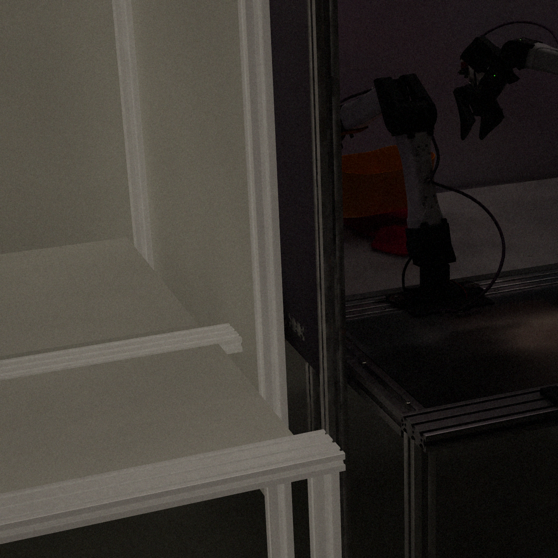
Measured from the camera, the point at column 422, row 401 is 1.78 m away.
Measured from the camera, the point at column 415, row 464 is 1.73 m away.
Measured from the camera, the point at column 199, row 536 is 2.82 m away.
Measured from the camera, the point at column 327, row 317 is 1.89 m away.
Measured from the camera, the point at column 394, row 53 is 2.93 m away.
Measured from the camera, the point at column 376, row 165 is 2.81 m away.
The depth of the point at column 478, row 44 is 2.53 m.
